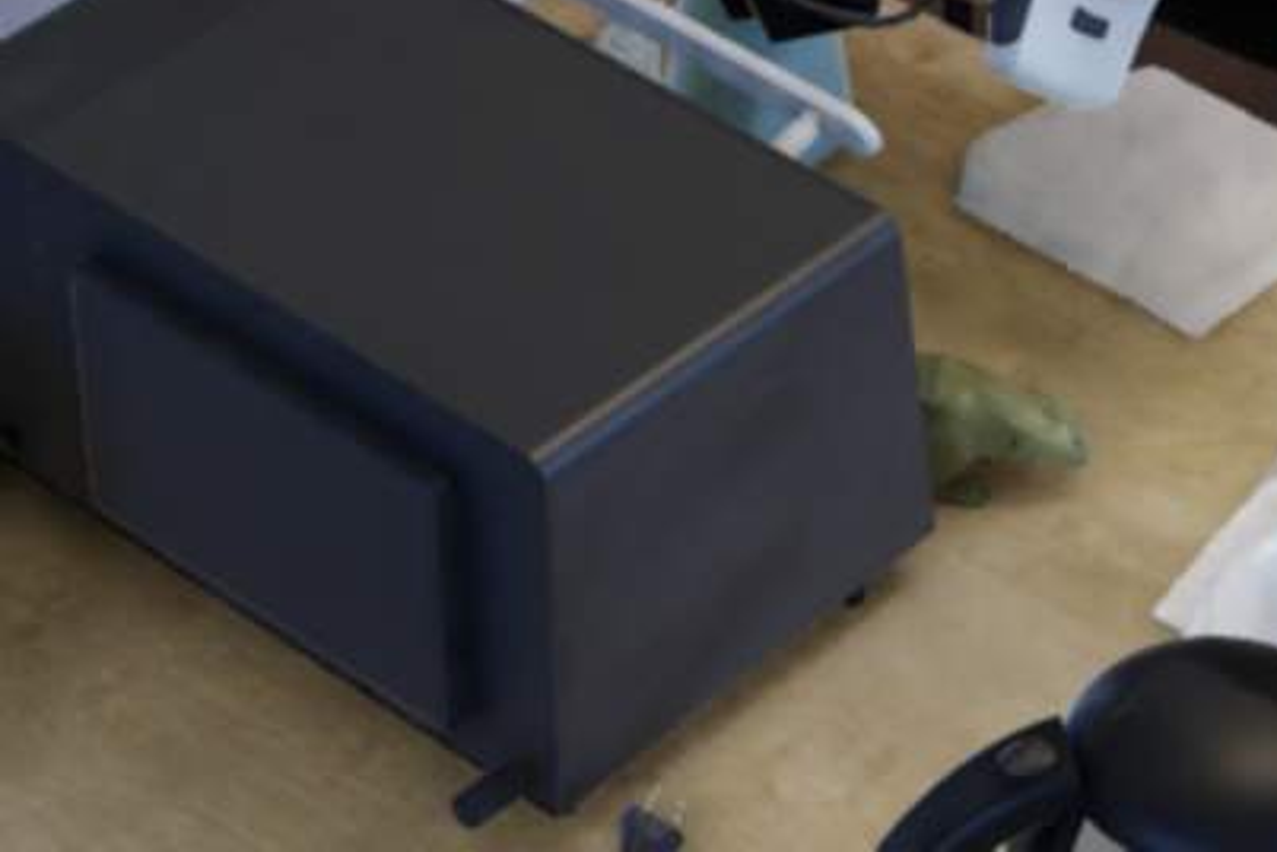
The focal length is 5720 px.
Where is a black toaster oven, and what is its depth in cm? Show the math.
Pixel: (503, 516)
Opposite edges: (216, 599), (680, 16)
Span in pixels = sqrt((680 - 216)^2 + (599 - 16)^2) = 745 px
Actual span: about 30.3 cm
Depth = focal length * actual span / span in pixels = 5720 * 30.3 / 745 = 232.6 cm
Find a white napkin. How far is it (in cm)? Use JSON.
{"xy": [1195, 230], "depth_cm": 257.8}
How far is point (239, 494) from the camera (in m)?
2.26
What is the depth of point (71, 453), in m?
2.37
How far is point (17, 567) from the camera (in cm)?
238.2
